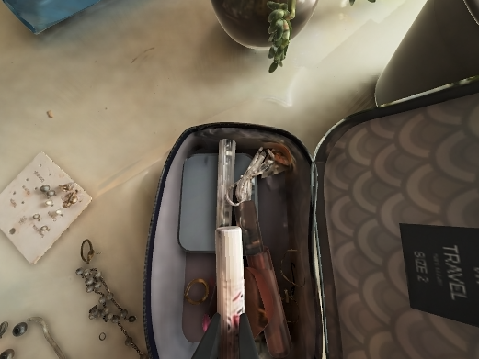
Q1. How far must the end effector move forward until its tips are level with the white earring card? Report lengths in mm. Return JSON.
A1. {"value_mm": 104}

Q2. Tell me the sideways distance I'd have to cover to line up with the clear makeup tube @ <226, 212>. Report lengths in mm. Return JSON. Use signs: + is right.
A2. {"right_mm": -8}

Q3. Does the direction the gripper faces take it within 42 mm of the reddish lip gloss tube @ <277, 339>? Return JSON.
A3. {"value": false}

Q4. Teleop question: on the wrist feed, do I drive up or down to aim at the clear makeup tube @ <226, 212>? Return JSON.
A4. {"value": "up"}

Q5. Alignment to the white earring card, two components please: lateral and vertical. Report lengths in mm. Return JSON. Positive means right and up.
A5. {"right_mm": -193, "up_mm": 25}

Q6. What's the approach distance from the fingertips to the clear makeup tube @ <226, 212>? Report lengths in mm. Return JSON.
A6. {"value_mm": 72}

